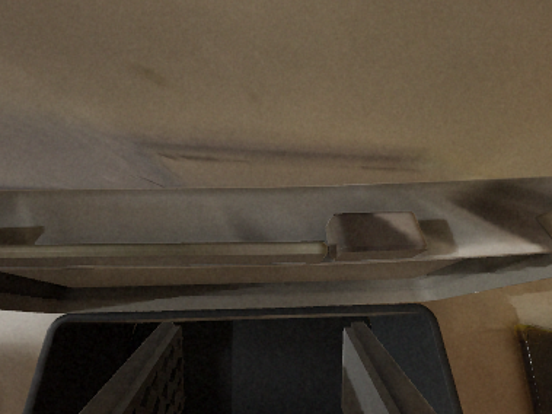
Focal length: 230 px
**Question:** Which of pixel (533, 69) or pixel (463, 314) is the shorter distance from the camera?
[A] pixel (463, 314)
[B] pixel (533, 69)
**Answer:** [B]

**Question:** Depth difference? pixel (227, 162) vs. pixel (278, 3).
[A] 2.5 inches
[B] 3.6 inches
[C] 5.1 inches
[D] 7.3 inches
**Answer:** [C]

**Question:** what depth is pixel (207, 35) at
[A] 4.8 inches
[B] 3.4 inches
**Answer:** [A]

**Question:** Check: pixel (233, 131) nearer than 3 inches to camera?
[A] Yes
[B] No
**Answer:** [B]

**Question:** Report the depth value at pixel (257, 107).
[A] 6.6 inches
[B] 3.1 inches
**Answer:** [A]

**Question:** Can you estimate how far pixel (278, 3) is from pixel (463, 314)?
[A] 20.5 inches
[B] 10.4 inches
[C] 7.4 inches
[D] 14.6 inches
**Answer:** [D]

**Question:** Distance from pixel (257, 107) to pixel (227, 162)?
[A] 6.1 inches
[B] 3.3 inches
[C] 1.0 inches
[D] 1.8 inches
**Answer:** [B]

